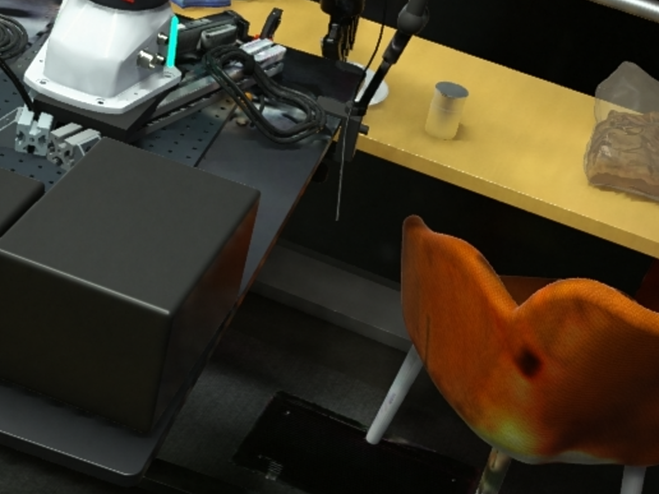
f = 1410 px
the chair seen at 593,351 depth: 2.06 m
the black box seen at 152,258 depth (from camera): 1.36 m
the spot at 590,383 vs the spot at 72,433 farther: the spot at 590,383
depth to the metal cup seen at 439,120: 2.37 m
